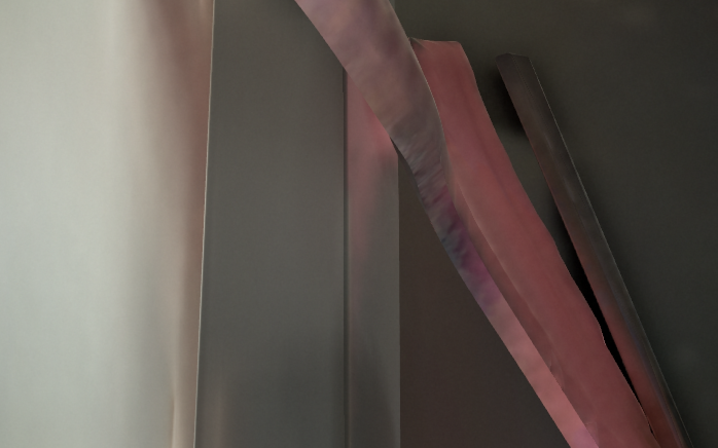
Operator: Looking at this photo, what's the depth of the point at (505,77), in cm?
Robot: 35.0 cm
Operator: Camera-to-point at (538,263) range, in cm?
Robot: 31.2 cm
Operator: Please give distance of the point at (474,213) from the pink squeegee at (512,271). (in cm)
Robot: 1.5 cm
